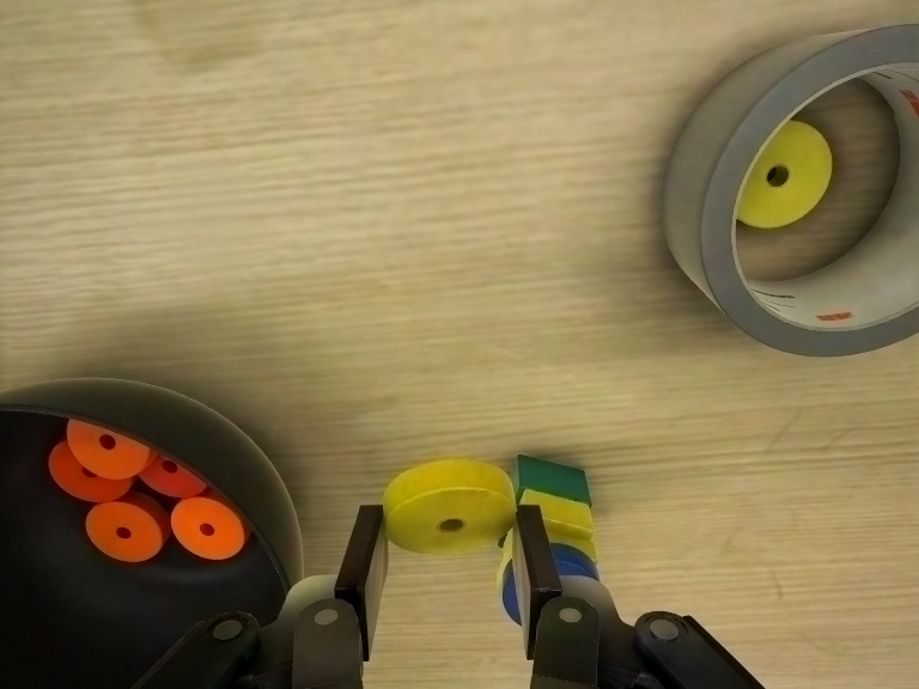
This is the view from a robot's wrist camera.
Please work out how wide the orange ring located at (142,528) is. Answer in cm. approximately 3.5 centimetres
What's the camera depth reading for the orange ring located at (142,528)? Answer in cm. approximately 28.3 centimetres
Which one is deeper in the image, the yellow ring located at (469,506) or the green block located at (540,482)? the green block
